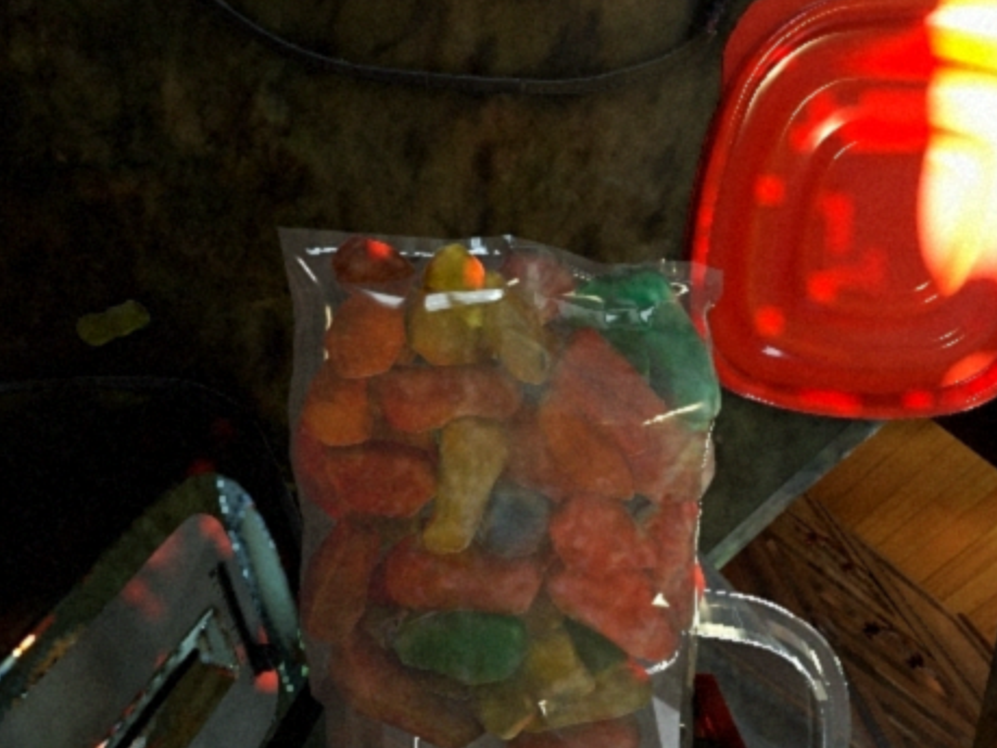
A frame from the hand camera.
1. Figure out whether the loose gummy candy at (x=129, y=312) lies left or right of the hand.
left
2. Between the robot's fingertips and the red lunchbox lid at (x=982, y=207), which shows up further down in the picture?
the robot's fingertips
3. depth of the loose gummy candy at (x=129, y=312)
around 243 millimetres
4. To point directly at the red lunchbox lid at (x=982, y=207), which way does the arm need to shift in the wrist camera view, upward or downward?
up
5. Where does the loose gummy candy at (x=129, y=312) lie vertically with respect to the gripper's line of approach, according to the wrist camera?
81 millimetres up
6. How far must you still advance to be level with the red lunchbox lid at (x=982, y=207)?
around 108 millimetres
